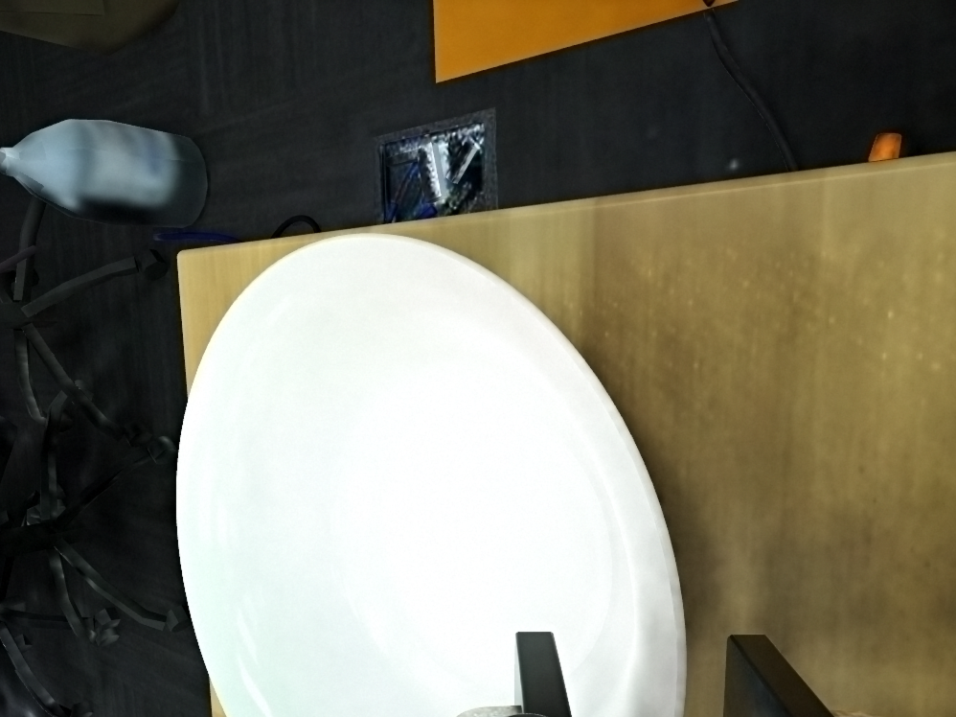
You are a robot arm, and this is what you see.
Aligning the TCP with the point at (386, 442) requires a shift to the left.
With respect to the gripper tips, the lateral displacement of the point at (348, 300) is 0.063 m left.
The fingertips would come level with the point at (348, 300) after a forward move of 0.042 m.
